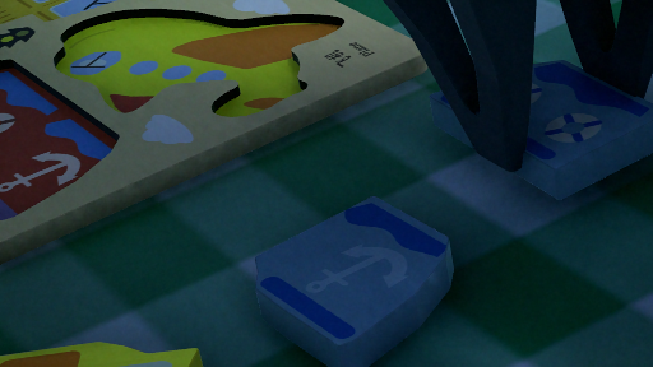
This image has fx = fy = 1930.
For this photo, is point x=83, y=55 or point x=434, y=282 closer to the camera?
1) point x=83, y=55 2) point x=434, y=282
2)
Point x=3, y=128 is how far from the camera?
1) 122 mm 2) 1018 mm 3) 502 mm 4) 247 mm
3)
Estimate how far point x=434, y=282 lies from point x=476, y=263 in the physical scene.
18 mm
Any idea how far point x=475, y=50 is from point x=3, y=128?
1) 155 mm 2) 272 mm
1)
